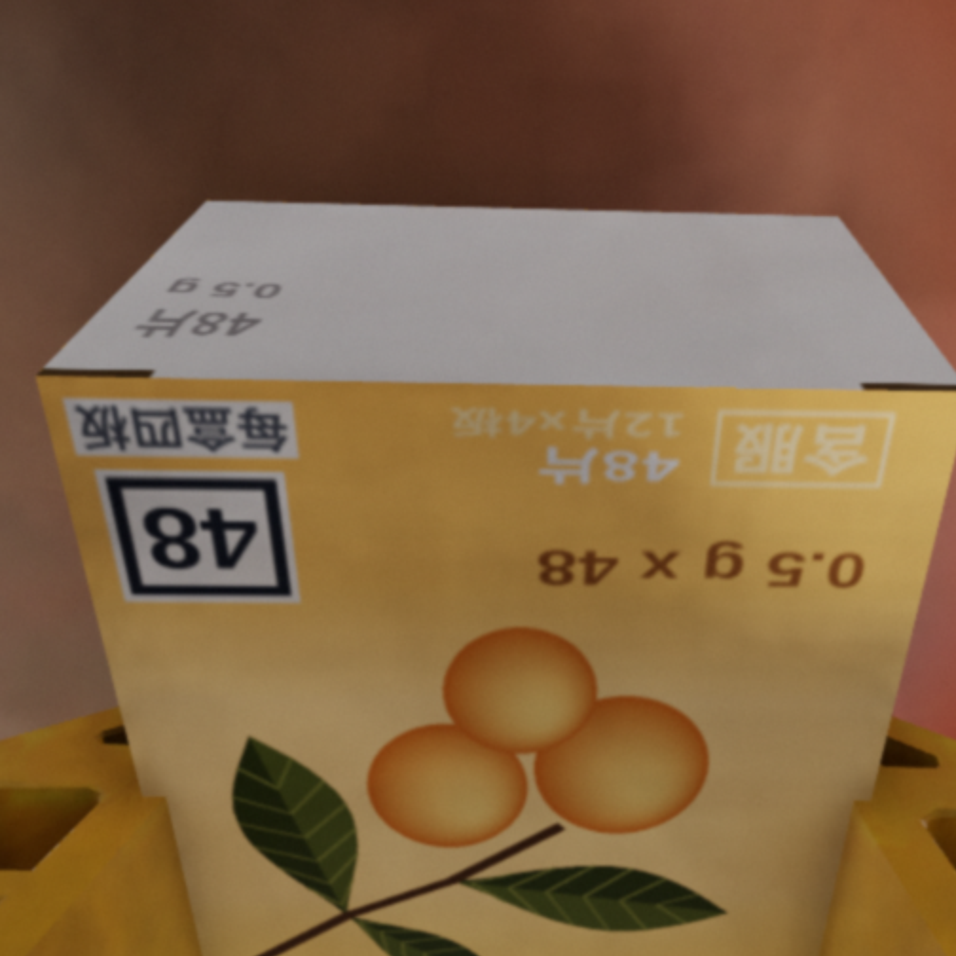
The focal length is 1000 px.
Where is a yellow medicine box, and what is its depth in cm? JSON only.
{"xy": [338, 509], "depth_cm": 5.8}
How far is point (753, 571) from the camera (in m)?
0.061
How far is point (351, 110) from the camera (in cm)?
13.4
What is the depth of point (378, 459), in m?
0.056
